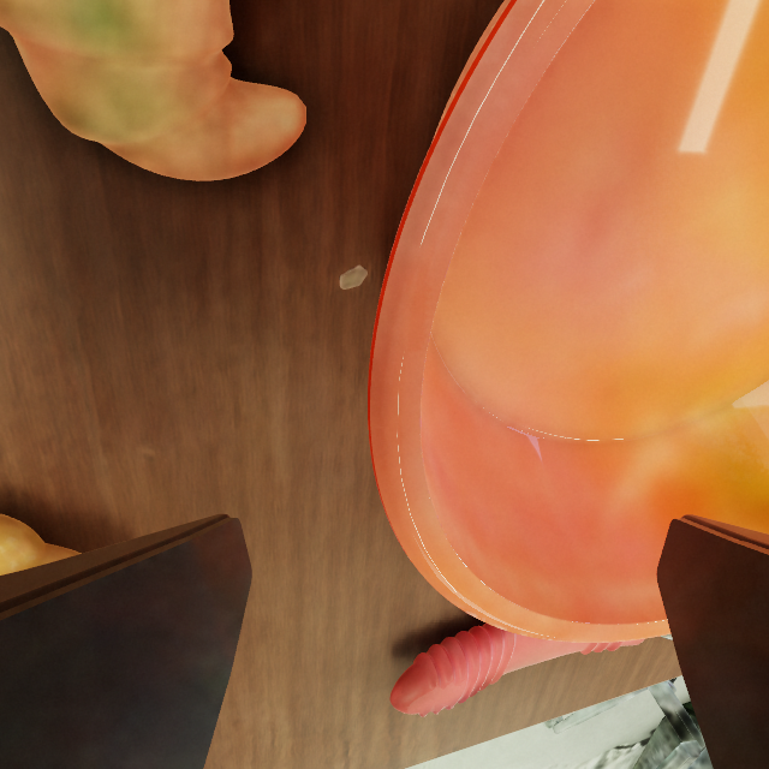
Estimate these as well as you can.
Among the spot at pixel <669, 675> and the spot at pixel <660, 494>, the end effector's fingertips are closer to the spot at pixel <660, 494>.
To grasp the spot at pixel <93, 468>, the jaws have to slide left.
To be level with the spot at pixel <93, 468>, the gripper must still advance 3.3 cm.
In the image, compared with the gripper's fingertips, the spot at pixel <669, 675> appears lower.
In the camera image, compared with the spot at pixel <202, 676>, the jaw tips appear higher.
